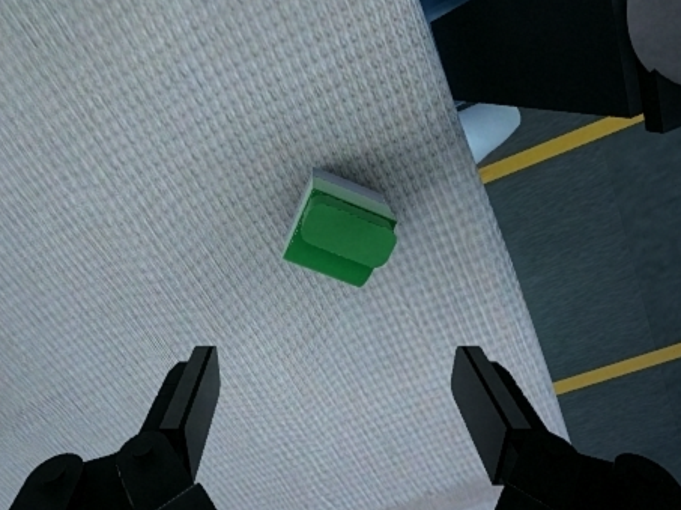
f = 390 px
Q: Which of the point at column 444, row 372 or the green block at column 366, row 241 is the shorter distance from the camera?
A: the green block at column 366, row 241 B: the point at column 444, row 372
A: A
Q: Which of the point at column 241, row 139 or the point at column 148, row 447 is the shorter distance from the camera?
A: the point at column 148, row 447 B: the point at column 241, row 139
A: A
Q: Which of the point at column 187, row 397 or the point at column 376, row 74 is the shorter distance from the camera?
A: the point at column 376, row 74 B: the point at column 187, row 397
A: B
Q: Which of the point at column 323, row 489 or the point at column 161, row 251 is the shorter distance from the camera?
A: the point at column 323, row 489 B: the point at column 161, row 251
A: B
